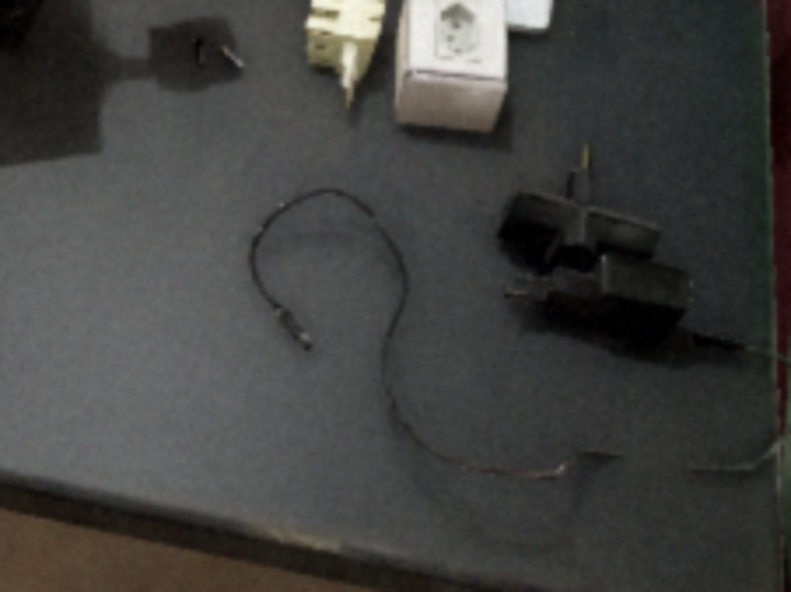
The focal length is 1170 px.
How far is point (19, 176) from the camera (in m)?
0.59
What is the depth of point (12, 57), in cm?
62.6
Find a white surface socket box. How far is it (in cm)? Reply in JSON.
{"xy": [453, 40], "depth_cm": 62.4}
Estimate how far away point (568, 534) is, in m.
0.52
